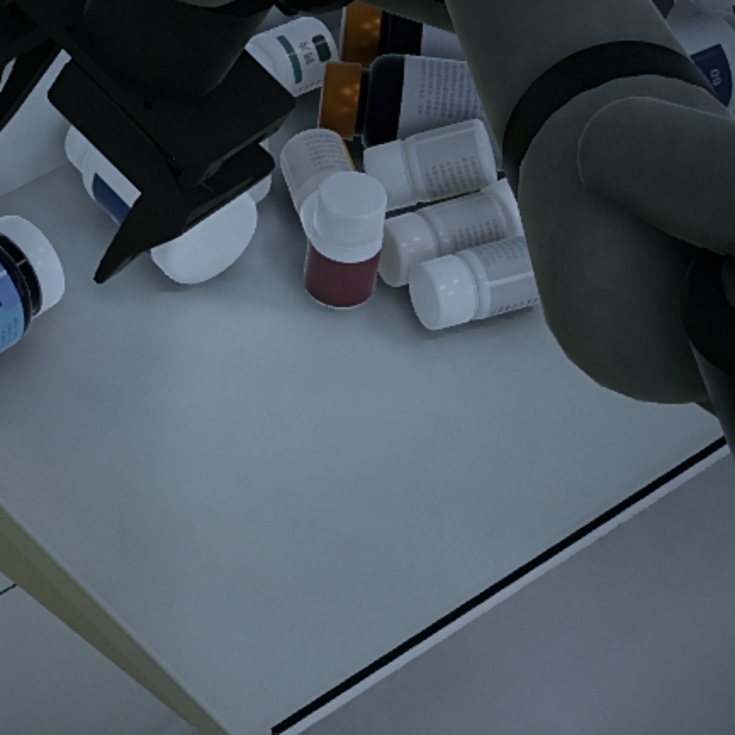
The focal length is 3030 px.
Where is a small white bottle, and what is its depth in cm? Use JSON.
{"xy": [452, 146], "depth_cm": 131.6}
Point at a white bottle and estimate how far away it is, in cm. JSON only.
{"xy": [318, 155], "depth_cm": 132.4}
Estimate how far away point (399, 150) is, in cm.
132.5
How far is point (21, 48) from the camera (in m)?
1.121
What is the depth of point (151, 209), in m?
1.089
